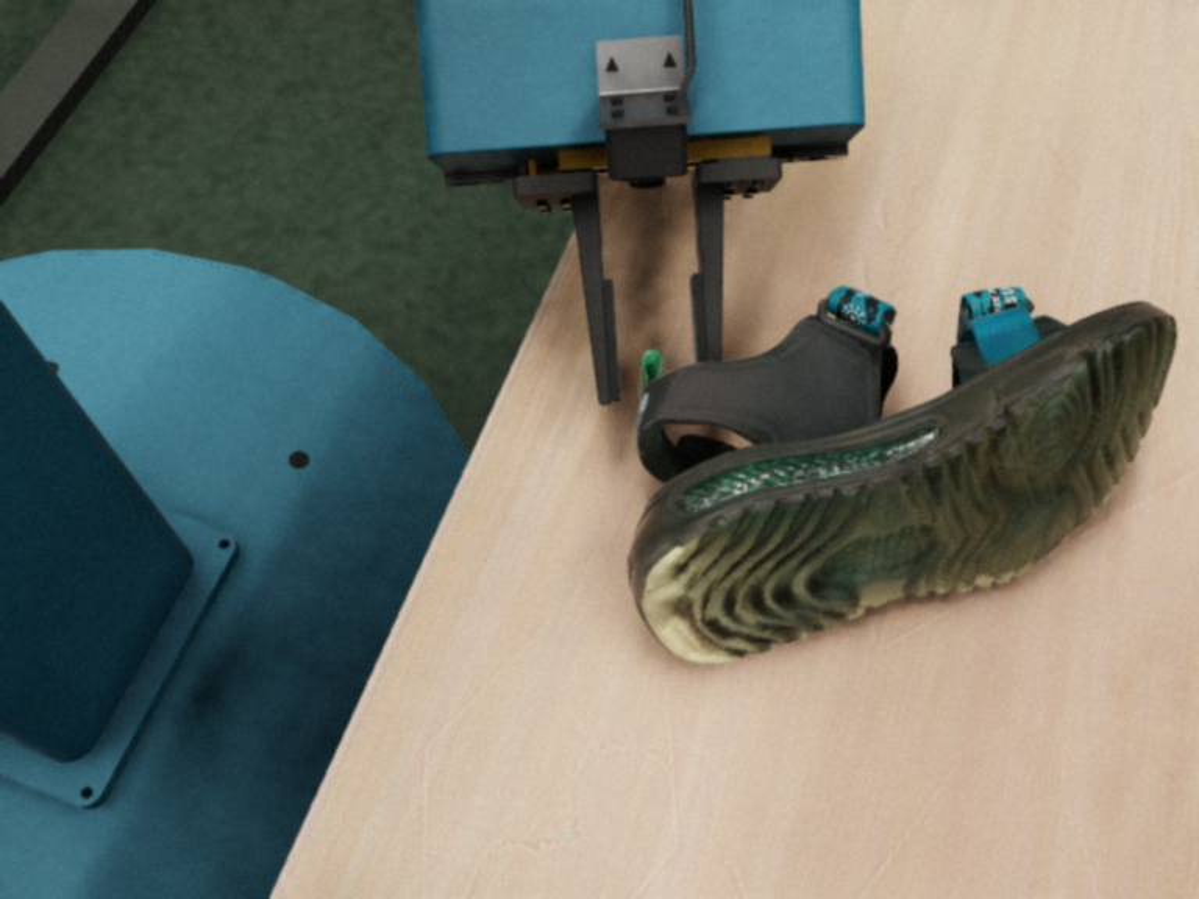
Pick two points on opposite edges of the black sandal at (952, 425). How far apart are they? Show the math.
Real size ≈ 17.6 cm
Edge pixels: (641, 516), (1172, 361)
Size in the image = √((1172 - 641)² + (516 - 361)²) = 553 px
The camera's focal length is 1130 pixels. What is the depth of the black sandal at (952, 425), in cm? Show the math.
Distance from the camera = focal length · real size / size in the image = 1130 · 17.6 / 553 = 36.0 cm
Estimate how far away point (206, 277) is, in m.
0.805
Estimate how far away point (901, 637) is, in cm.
37.8
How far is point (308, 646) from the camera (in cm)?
69.2
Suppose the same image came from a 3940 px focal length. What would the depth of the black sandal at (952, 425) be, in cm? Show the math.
Distance from the camera = focal length · real size / size in the image = 3940 · 17.6 / 553 = 125.4 cm
